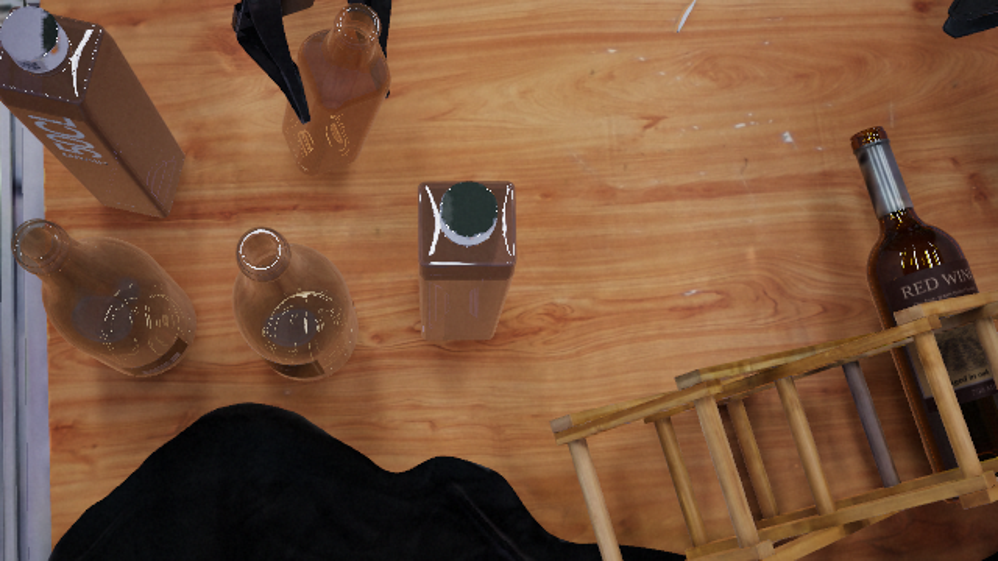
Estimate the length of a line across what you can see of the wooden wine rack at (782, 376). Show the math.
Actual size ≈ 13.0 cm
Opposite edges: (772, 353), (828, 543)
Apparent size = √((828 - 772)² + (543 - 353)²) = 198 px
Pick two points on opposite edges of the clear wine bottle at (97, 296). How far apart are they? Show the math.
Actual size ≈ 8.0 cm
Opposite edges: (72, 345), (127, 242)
Apparent size = √((127 - 72)² + (345 - 242)²) = 117 px
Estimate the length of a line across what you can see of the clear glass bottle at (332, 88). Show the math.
Actual size ≈ 5.6 cm
Opposite edges: (302, 82), (383, 99)
Apparent size = √((383 - 302)² + (99 - 82)²) = 83 px
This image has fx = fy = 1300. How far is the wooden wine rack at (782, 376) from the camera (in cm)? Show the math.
Distance from the camera = focal length × actual size / apparent size = 1300 × 13.0 / 198 = 85.4 cm
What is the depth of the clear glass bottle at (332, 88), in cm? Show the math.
Distance from the camera = focal length × actual size / apparent size = 1300 × 5.6 / 83 = 87.7 cm
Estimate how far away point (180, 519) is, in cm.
100.5
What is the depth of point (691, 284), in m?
1.07
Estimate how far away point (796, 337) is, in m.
1.07
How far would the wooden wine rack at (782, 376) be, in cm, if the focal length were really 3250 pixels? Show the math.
Distance from the camera = focal length × actual size / apparent size = 3250 × 13.0 / 198 = 213.4 cm
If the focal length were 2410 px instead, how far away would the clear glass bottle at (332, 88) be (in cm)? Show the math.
Distance from the camera = focal length × actual size / apparent size = 2410 × 5.6 / 83 = 162.6 cm
